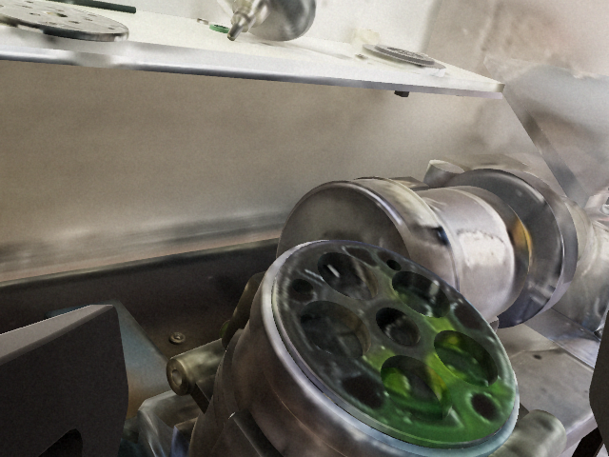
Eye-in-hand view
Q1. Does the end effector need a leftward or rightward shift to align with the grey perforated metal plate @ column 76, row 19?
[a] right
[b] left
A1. [b] left

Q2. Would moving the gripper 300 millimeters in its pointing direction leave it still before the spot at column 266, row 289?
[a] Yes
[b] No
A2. [b] No

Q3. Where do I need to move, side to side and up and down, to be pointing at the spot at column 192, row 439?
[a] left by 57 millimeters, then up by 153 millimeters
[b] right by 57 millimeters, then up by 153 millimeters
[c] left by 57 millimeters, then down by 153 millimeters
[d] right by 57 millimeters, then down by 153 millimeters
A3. [c] left by 57 millimeters, then down by 153 millimeters

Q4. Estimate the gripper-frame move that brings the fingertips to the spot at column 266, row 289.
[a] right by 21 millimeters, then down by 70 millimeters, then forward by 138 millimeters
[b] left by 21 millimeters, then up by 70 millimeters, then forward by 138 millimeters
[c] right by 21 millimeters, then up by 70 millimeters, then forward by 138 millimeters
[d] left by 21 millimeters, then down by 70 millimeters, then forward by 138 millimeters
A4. [d] left by 21 millimeters, then down by 70 millimeters, then forward by 138 millimeters

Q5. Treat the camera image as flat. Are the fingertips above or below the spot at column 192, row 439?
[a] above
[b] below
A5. [a] above

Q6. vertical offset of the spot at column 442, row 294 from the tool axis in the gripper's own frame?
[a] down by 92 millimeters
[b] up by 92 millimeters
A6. [a] down by 92 millimeters

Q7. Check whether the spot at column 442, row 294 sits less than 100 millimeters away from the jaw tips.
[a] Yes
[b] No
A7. [b] No

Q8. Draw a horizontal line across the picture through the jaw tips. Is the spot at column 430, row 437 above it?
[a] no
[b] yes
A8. [a] no

